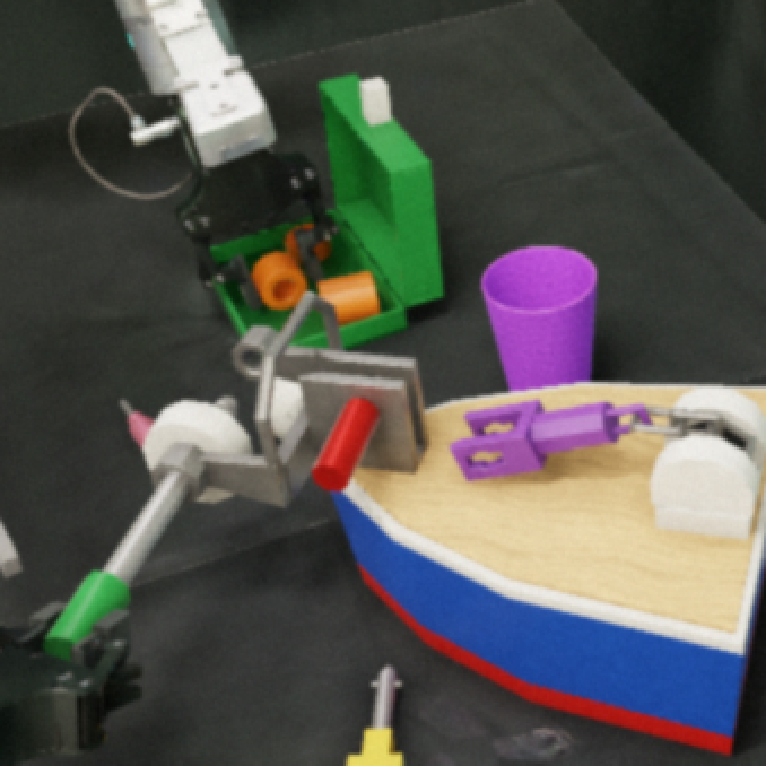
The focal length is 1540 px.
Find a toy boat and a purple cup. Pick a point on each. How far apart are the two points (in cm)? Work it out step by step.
Toy boat: at (525, 572), depth: about 65.4 cm
Purple cup: at (527, 331), depth: about 82.5 cm
Difference in the image plane: about 9.1 cm
Depth difference = 82.5 - 65.4 = 17.1 cm
Distance = sqrt(difference in the image plane^2 + depth difference^2) = sqrt(9.1^2 + 17.1^2) = 19.4 cm
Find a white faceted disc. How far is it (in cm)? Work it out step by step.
Pixel: (224, 432)
Edge pixels: (147, 437), (241, 424)
Span in the image = sqrt((241 - 147)^2 + (437 - 424)^2) = 95 px
Actual span: about 4.4 cm
Depth = focal length * actual span / span in the image = 1540 * 4.4 / 95 = 71.3 cm
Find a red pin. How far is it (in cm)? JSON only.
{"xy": [331, 462], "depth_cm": 66.3}
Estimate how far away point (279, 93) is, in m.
1.248
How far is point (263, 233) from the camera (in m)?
1.036
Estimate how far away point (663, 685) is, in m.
0.650
